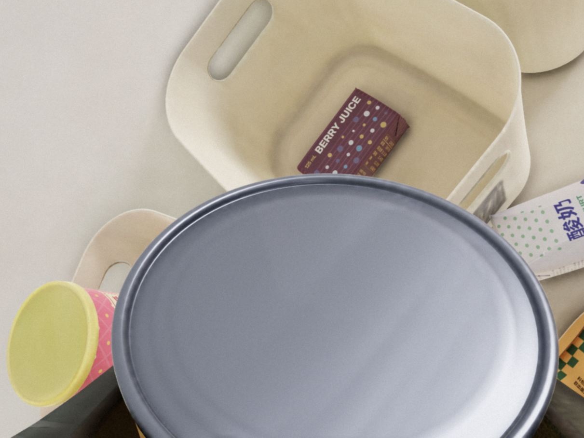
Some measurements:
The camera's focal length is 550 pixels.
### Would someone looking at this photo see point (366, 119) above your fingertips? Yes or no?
Yes

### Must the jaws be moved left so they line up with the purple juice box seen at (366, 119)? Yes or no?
No

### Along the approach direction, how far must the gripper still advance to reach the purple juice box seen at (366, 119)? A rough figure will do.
About 35 cm

